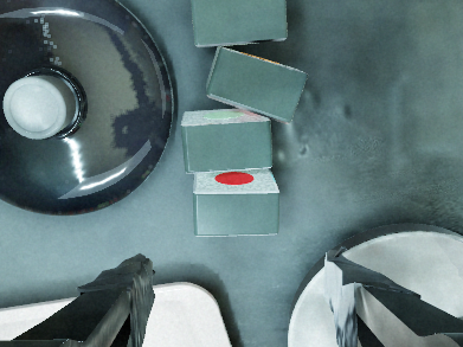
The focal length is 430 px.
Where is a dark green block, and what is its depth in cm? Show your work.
Position in the image: (205, 135)
Endpoints: (182, 142), (271, 137)
Apparent span = √((271 − 182)² + (142 − 137)²) = 89 px
Real span ≈ 3.7 cm
Depth = focal length × real span ÷ apparent span = 430 × 3.7 ÷ 89 = 17.9 cm
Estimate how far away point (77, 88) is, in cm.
19.0
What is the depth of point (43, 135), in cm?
18.0
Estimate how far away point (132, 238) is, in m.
0.228
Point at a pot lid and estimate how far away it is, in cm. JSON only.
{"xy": [39, 113], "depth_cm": 17.8}
